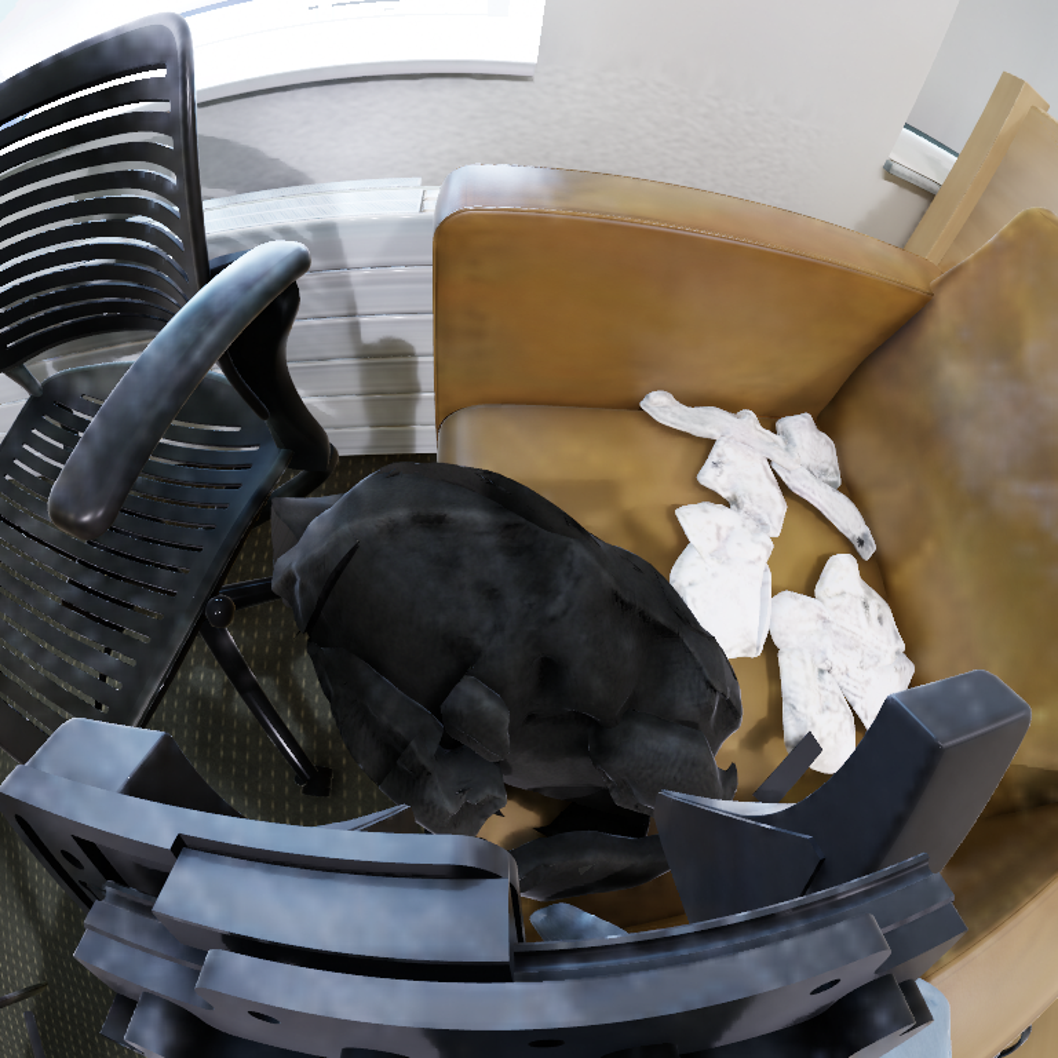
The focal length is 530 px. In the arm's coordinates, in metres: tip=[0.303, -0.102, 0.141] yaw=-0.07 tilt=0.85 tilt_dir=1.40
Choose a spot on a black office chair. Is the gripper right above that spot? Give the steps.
Black office chair: pixel (259, 397)
Going straight down, the gripper lands at: (504, 804)
Gap right in the picture: about -0.199 m
Gap up in the picture: about 0.307 m
Picture right, in the arm's axes = (cos(yaw), sin(yaw)) = (cos(-0.07), sin(-0.07)) = (0.998, -0.070)
Picture up, in the arm's axes = (-sin(yaw), cos(yaw)) = (0.070, 0.998)
Move = gap right * picture right + gap up * picture up = -0.199 * (0.998, -0.070) + 0.307 * (0.070, 0.998) = (-0.177, 0.320) m
Target = tip + move = (0.303, -0.102) + (-0.177, 0.320) = (0.126, 0.218) m
Distance to move = sqrt((-0.177)^2 + 0.320^2) = 0.366 m
Lined up (within 0.02 m)? 0.366 >= 0.02, so no
